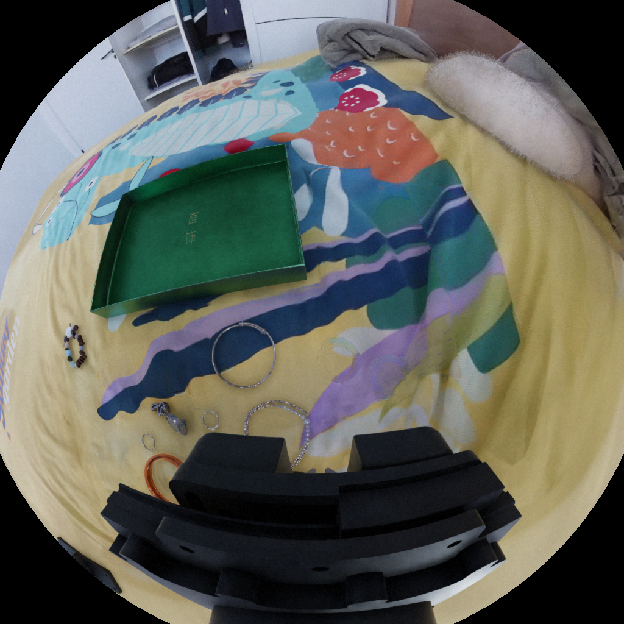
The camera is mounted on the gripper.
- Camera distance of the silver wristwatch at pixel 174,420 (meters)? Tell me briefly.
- The silver wristwatch at pixel 174,420 has a depth from the camera of 0.191m.
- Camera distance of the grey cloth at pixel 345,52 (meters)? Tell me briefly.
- The grey cloth at pixel 345,52 has a depth from the camera of 0.348m.
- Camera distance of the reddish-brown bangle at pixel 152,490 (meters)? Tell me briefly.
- The reddish-brown bangle at pixel 152,490 has a depth from the camera of 0.173m.
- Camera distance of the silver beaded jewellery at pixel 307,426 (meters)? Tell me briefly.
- The silver beaded jewellery at pixel 307,426 has a depth from the camera of 0.207m.
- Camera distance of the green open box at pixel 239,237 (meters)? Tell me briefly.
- The green open box at pixel 239,237 has a depth from the camera of 0.273m.
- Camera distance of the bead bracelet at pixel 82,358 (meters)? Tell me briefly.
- The bead bracelet at pixel 82,358 has a depth from the camera of 0.225m.
